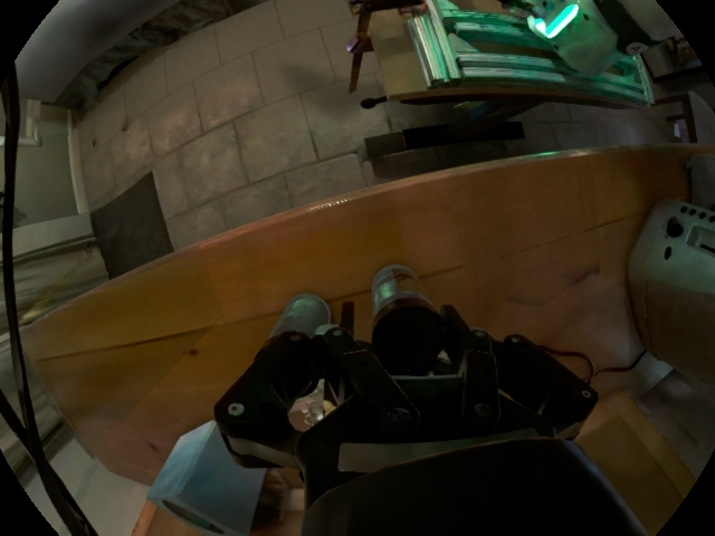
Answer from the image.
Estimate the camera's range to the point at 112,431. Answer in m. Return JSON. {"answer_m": 0.344}
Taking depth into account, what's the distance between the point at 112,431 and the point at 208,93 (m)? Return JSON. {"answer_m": 1.315}
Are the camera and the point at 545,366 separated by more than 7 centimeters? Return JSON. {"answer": true}
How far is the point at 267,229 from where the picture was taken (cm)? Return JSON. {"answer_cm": 23.0}
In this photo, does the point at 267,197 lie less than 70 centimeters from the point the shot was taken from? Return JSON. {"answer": false}
